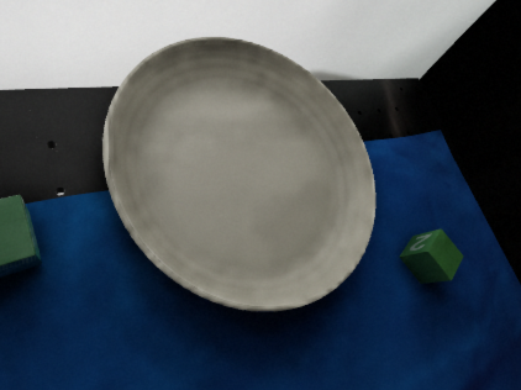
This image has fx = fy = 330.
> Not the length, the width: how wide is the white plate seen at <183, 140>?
Around 7.8 inches
